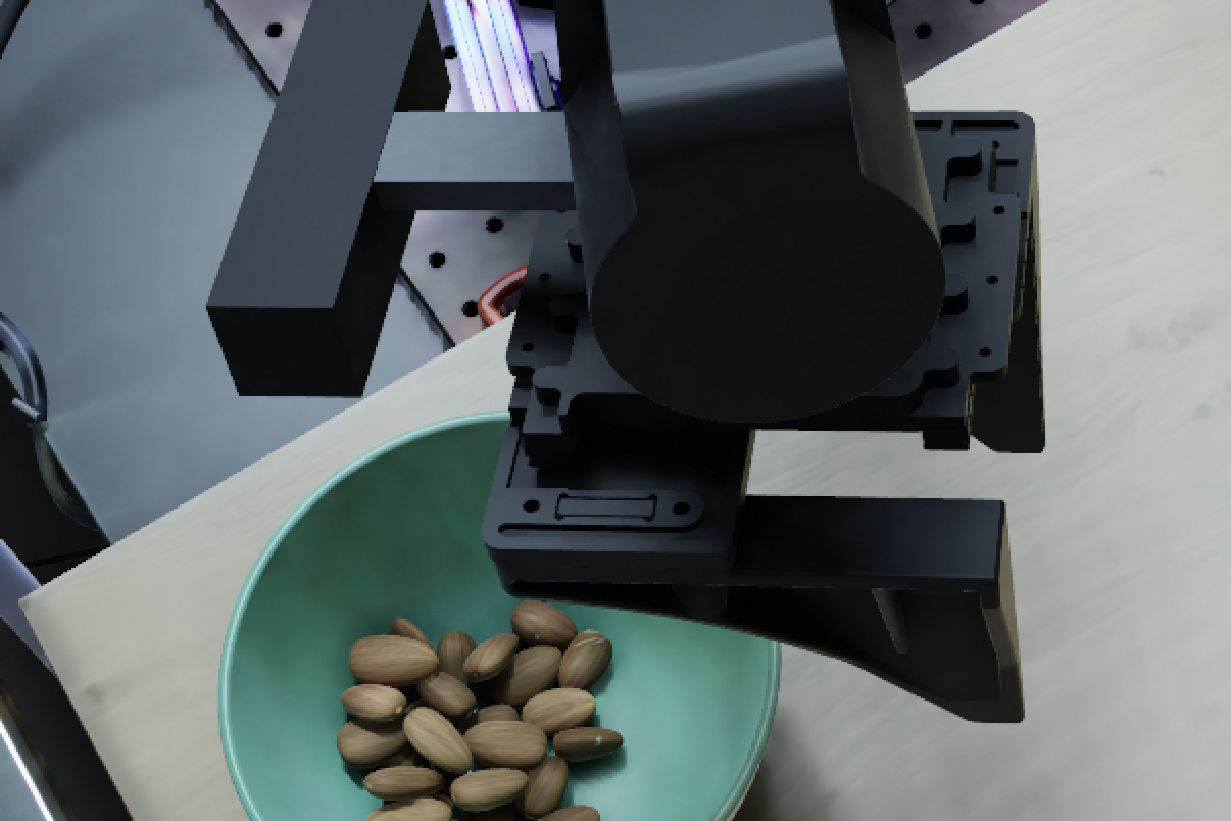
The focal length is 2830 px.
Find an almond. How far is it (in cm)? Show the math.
Location: (390, 703)
Edge pixels: (342, 702), (406, 702)
Apparent span = 406 − 342 = 64 px
Real span ≈ 1.8 cm
Depth = focal length × real span / apparent span = 2830 × 1.8 / 64 = 79.6 cm
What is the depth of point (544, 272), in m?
0.58
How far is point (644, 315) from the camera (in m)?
0.45
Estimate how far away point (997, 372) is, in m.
0.55
